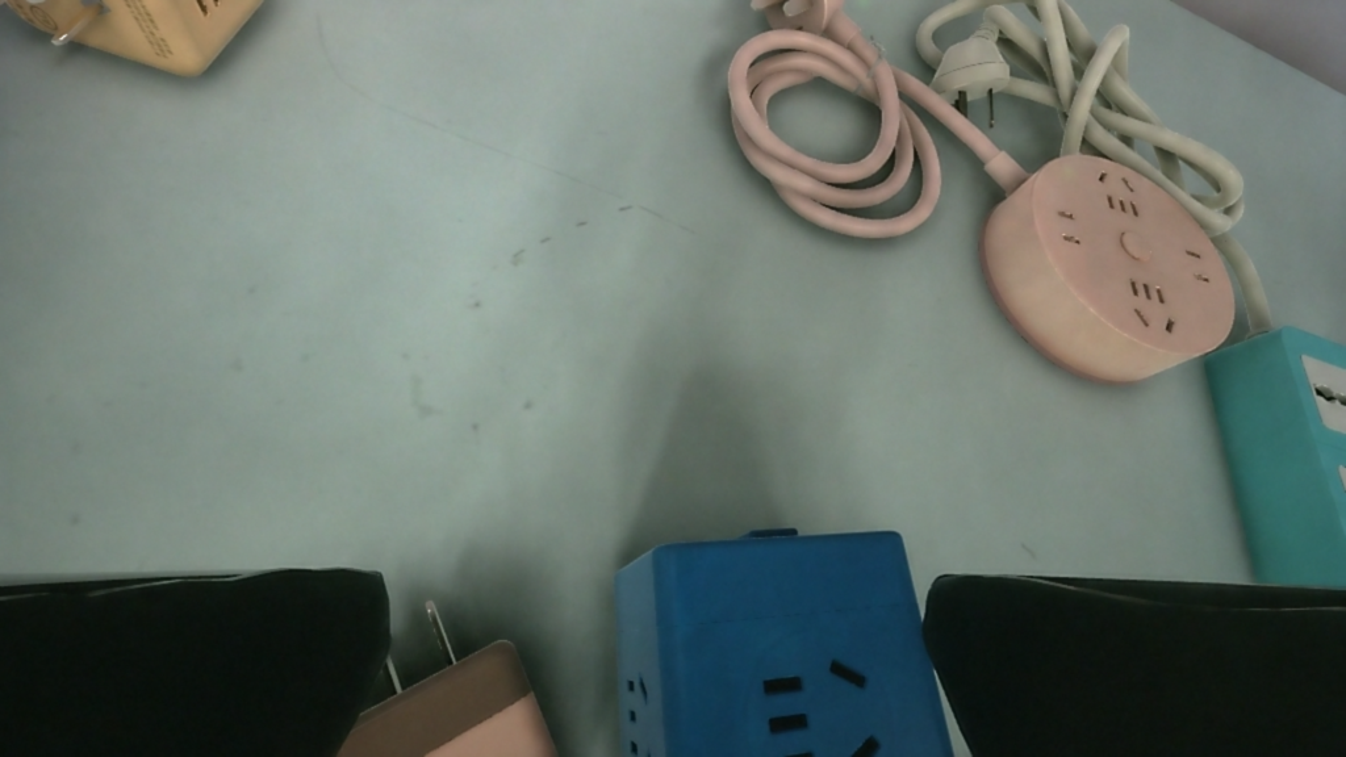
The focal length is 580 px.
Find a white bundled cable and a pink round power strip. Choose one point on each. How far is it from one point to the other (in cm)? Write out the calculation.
White bundled cable: at (964, 82), depth ≈ 27.1 cm
Pink round power strip: at (1052, 256), depth ≈ 23.0 cm
Offset across the image ≈ 9.1 cm
Depth offset = 27.1 - 23.0 = 4.1 cm
Total distance = √(offset across the image² + depth offset²) = √(9.1² + 4.1²) = 10.0 cm
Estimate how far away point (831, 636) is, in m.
0.118
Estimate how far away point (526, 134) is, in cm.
22.7
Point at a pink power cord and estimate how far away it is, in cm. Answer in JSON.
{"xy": [931, 100], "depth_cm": 27.5}
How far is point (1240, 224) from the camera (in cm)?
33.1
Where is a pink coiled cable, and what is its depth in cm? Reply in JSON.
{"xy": [843, 68], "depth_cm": 27.5}
